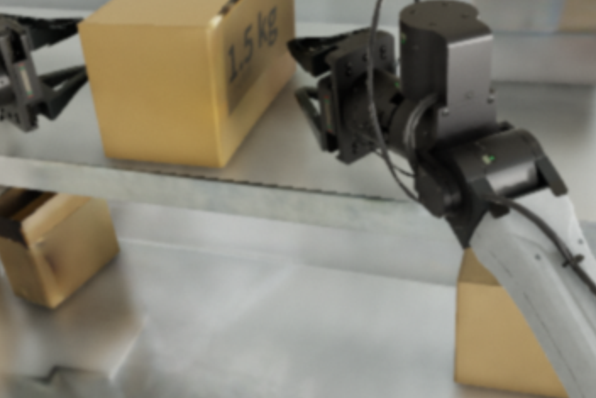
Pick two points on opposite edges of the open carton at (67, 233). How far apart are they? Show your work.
Real span ≈ 18.1 cm
Endpoints: (0, 260), (110, 216)
Apparent span = √((110 − 0)² + (260 − 216)²) = 118 px
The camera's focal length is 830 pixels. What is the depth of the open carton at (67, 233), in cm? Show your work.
Distance from the camera = focal length × real span / apparent span = 830 × 18.1 / 118 = 127.3 cm
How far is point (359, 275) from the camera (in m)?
1.286
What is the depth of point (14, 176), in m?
0.852
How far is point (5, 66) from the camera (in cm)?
77.1
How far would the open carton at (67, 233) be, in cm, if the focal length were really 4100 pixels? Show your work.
Distance from the camera = focal length × real span / apparent span = 4100 × 18.1 / 118 = 628.9 cm
